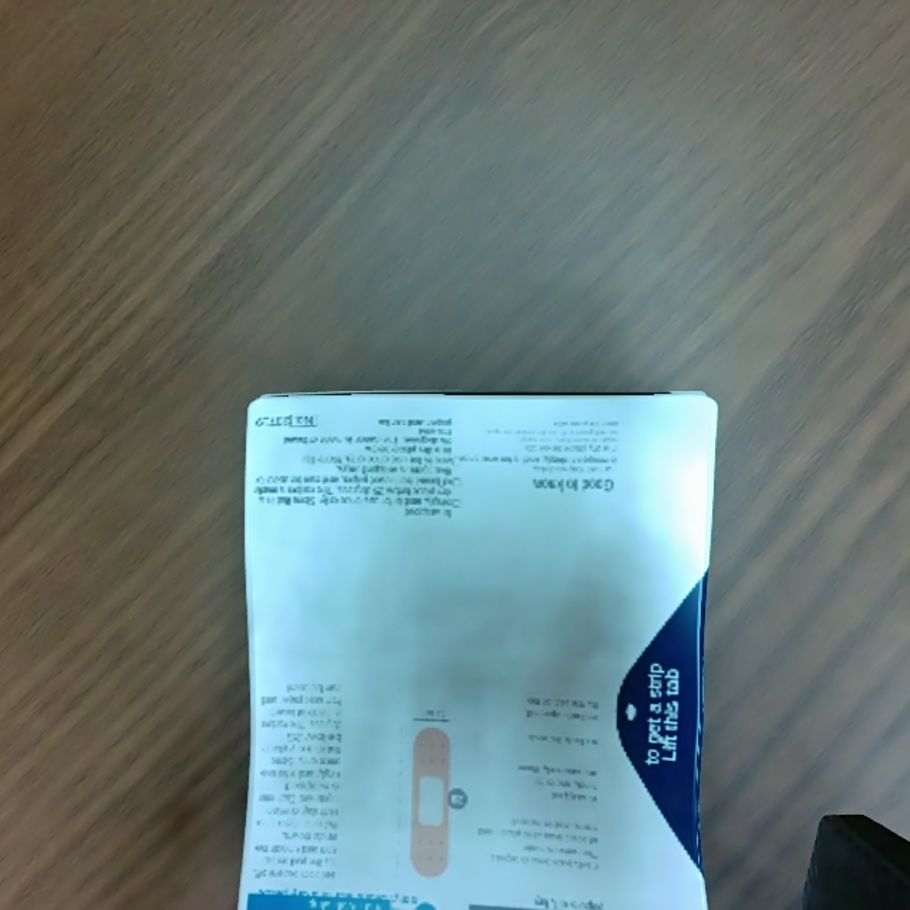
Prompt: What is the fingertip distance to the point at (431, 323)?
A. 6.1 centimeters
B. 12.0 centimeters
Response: B

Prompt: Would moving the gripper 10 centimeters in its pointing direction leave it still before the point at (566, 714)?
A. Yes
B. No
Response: B

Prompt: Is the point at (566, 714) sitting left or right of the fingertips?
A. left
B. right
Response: B

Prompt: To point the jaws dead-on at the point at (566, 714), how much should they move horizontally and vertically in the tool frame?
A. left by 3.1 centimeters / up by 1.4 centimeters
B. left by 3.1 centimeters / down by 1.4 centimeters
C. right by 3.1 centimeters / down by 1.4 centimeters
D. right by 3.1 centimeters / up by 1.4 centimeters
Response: C

